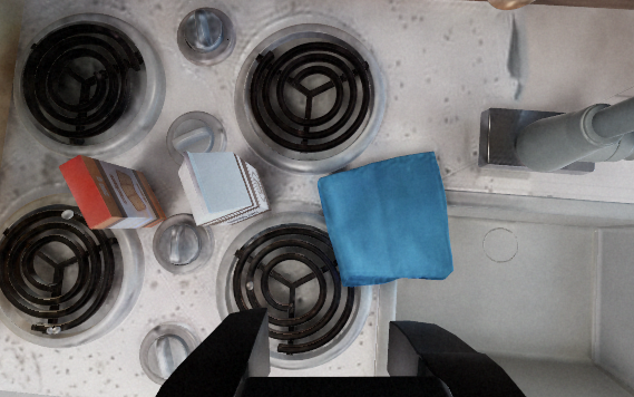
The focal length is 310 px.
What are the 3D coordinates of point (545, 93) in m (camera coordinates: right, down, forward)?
(0.204, -0.093, 0.279)

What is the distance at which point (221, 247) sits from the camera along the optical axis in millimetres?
279

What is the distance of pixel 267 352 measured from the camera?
10.6 centimetres

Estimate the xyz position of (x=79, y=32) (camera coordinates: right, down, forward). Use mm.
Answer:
(-211, -147, 284)

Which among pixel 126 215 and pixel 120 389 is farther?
pixel 120 389

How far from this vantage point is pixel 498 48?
0.933 feet

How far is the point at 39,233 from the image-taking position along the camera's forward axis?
0.883 ft

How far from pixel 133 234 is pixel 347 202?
0.189m

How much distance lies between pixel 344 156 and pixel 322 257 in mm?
87

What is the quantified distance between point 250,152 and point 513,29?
26.2 cm

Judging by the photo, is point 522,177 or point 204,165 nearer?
point 204,165

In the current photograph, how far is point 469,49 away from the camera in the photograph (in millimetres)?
285

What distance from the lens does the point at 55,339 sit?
264mm

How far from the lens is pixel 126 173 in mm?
258

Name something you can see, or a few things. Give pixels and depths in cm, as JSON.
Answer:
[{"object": "blue folded cloth", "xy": [383, 242], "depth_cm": 25.7}, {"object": "tap spout", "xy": [626, 118], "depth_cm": 17.8}, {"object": "stove knob", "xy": [206, 40], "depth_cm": 27.7}]

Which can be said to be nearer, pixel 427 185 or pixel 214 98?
pixel 427 185

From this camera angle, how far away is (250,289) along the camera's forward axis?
25.4cm

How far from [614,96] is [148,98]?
1.350ft
